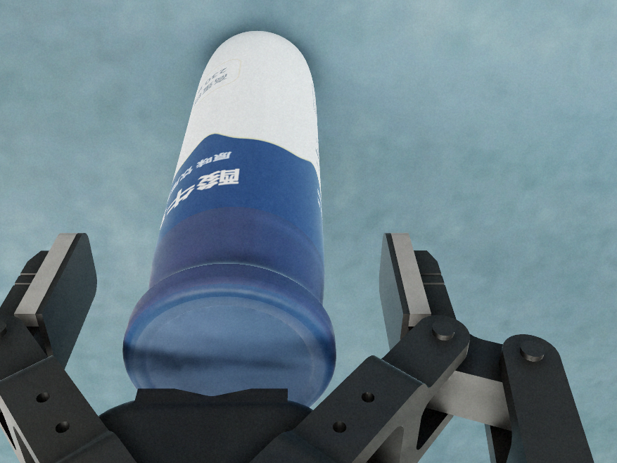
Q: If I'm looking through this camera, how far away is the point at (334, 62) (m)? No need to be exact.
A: Close to 0.28 m.
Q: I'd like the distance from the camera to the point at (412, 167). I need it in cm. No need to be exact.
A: It's roughly 31 cm from the lens.
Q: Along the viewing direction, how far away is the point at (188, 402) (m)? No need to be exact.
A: 0.13 m or so.
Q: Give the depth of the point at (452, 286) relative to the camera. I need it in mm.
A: Its depth is about 359 mm.
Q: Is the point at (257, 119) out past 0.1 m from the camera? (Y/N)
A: Y
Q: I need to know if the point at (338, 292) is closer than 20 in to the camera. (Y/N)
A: Y
